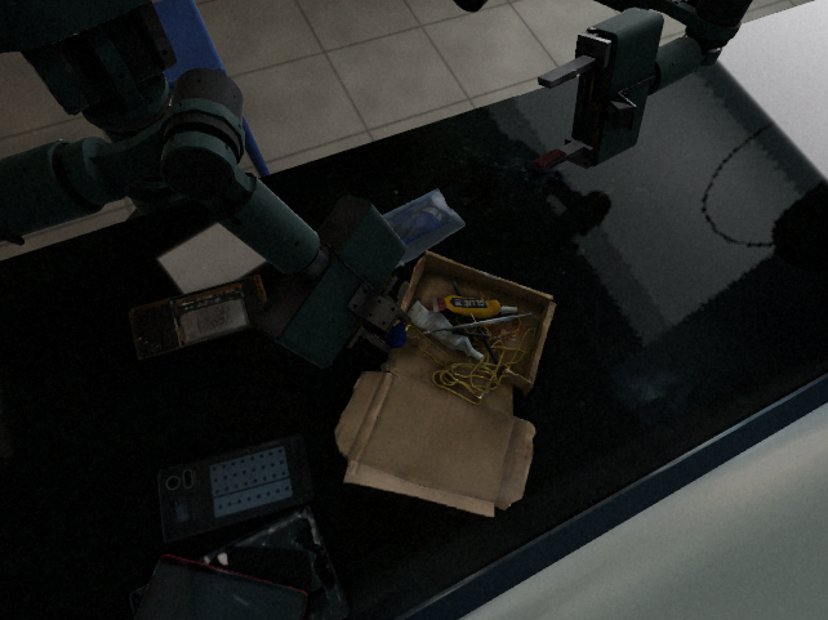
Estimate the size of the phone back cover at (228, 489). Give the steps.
Physical size ≈ 15.9 cm
Opposite edges: (160, 508), (309, 468)
Size in pixels = √((309 - 160)² + (508 - 468)²) = 154 px
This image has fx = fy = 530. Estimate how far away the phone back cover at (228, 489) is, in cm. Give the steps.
Depth = focal length · physical size / size in pixels = 530 · 15.9 / 154 = 54.7 cm
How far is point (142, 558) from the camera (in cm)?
54.7
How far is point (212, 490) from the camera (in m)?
0.578
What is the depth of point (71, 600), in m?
0.528
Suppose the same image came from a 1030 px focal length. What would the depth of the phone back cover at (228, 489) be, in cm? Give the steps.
Depth = focal length · physical size / size in pixels = 1030 · 15.9 / 154 = 106.3 cm
